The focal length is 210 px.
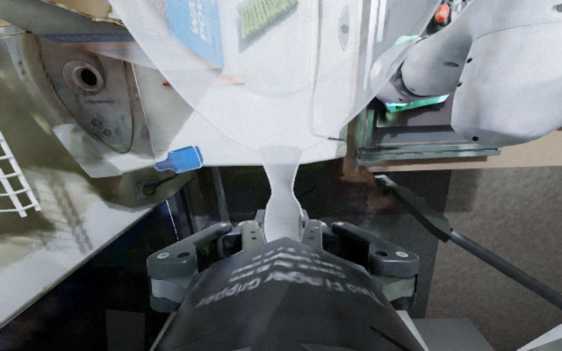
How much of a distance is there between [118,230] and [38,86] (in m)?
0.650

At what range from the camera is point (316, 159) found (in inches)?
23.48

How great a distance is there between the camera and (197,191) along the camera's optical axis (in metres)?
1.554

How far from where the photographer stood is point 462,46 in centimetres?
31.5

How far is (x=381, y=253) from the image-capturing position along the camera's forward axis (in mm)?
107

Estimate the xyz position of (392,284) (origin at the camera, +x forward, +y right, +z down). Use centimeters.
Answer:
(9.6, 5.2, 5.1)

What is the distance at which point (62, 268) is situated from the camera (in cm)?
64.3

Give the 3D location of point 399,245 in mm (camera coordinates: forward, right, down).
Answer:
(1753, 1012, 594)

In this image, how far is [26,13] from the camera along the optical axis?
20.9cm

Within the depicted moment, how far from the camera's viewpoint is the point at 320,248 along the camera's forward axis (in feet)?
0.339

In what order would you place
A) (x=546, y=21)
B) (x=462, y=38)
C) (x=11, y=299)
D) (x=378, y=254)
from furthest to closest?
1. (x=11, y=299)
2. (x=462, y=38)
3. (x=546, y=21)
4. (x=378, y=254)

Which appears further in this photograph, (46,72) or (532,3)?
(46,72)

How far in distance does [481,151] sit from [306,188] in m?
1.080

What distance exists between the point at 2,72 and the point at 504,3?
1.031 meters

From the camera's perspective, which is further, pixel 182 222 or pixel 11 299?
pixel 182 222

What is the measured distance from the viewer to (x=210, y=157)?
57.9 centimetres

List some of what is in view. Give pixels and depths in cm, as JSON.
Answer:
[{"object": "small blue scoop", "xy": [193, 154], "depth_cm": 57.6}]

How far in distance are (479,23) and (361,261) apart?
34.6 centimetres
